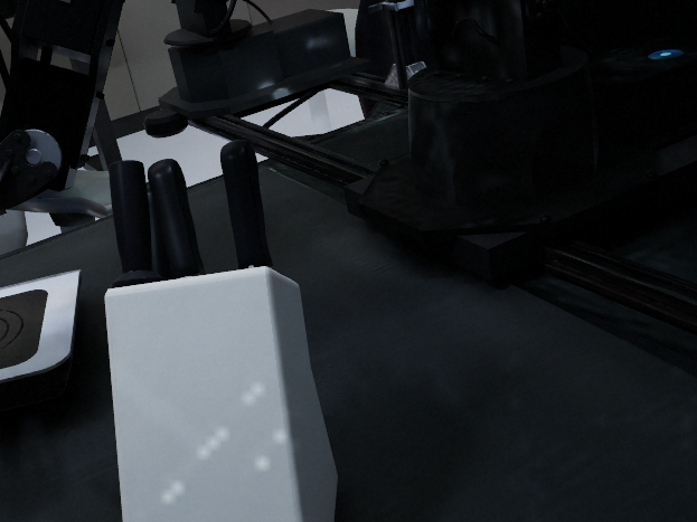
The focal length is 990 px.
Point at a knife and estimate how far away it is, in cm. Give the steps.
Location: (250, 217)
Opposite edges: (229, 208), (261, 202)
Size in pixels = √((261 - 229)² + (208 - 202)²) = 33 px
True size ≈ 1.4 cm
Depth = focal length · true size / size in pixels = 990 · 1.4 / 33 = 42.0 cm
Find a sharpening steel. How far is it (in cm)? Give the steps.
Location: (137, 216)
Opposite edges: (120, 160), (138, 284)
Size in pixels = √((138 - 120)² + (284 - 160)²) = 125 px
True size ≈ 5.4 cm
Depth = focal length · true size / size in pixels = 990 · 5.4 / 125 = 42.8 cm
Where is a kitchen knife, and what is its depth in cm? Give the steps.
Location: (182, 233)
Opposite edges: (158, 223), (191, 215)
Size in pixels = √((191 - 158)² + (223 - 215)²) = 34 px
True size ≈ 1.5 cm
Depth = focal length · true size / size in pixels = 990 · 1.5 / 34 = 43.7 cm
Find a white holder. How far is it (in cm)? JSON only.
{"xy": [215, 447], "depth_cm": 39.1}
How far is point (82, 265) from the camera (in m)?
0.815
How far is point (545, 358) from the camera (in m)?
0.553
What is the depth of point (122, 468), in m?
0.397
